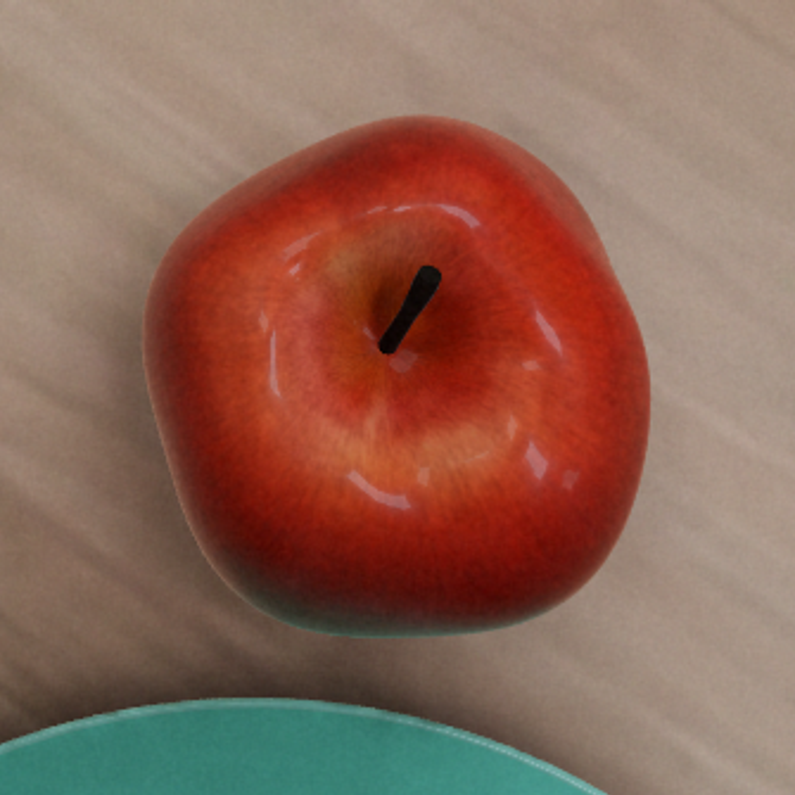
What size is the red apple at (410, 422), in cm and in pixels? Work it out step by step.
Real size ≈ 6.6 cm
Endpoints: (329, 137), (471, 633)
Apparent size = √((471 − 329)² + (633 − 137)²) = 516 px
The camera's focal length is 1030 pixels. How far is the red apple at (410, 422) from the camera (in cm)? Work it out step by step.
Depth = focal length × real size ÷ apparent size = 1030 × 6.6 ÷ 516 = 13.2 cm
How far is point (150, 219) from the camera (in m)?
0.20
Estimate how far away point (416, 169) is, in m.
0.13
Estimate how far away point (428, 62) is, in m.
0.20
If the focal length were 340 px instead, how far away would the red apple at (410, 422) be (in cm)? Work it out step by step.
Depth = focal length × real size ÷ apparent size = 340 × 6.6 ÷ 516 = 4.3 cm
